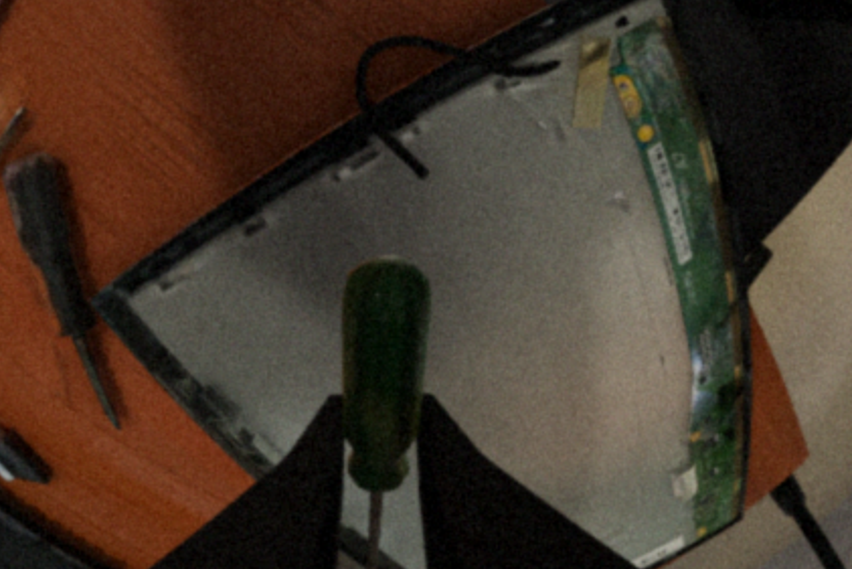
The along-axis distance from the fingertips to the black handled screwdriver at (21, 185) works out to 2.0 inches.
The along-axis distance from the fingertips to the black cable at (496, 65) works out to 2.0 inches.
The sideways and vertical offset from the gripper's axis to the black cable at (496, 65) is 1.3 inches right and 3.1 inches up.
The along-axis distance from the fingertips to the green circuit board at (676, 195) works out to 2.1 inches.
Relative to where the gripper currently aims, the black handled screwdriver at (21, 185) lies 5.1 inches left and 1.8 inches up.
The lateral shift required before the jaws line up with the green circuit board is 4.1 inches right.
